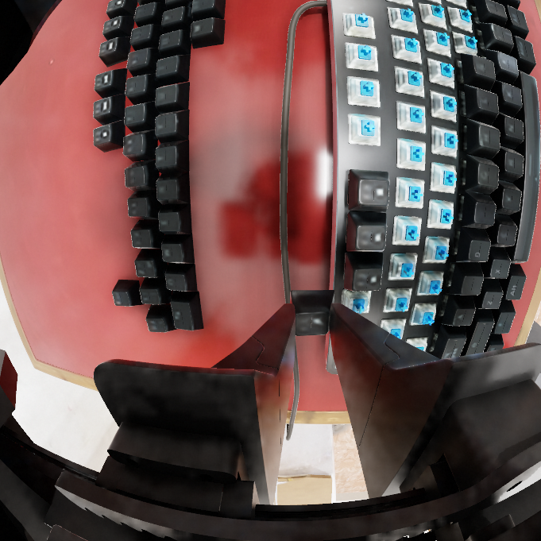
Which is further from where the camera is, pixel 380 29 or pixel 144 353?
pixel 144 353

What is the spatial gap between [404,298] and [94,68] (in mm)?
242

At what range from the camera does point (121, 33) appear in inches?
4.16

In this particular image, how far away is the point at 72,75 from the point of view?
0.396 ft

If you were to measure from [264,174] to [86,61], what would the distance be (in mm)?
158

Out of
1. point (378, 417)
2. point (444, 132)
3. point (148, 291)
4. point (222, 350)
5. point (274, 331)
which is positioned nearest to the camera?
point (378, 417)

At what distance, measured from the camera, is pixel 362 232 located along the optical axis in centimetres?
10.6

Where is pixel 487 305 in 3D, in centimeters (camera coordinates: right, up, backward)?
(12.2, -1.9, -11.7)

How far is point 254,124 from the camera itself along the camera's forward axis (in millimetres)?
128

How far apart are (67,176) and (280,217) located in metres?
0.156

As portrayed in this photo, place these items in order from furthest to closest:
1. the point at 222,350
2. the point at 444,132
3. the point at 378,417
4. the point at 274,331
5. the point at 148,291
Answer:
the point at 222,350 → the point at 148,291 → the point at 444,132 → the point at 274,331 → the point at 378,417

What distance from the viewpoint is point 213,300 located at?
0.547 ft

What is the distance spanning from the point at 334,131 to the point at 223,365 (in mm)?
117

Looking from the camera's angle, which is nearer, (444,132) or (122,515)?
(122,515)

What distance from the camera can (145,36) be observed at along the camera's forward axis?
0.103m

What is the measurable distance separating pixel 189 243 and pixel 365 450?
13.4cm

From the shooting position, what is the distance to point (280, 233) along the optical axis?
0.143 metres

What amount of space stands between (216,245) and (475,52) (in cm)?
18.8

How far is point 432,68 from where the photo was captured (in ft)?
0.295

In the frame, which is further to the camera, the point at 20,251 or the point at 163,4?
the point at 20,251

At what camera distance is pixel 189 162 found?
0.139 metres

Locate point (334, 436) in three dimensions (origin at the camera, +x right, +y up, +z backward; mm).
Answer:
(365, -974, -1348)

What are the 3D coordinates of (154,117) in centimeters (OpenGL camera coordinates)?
(-6.7, 8.7, -12.8)
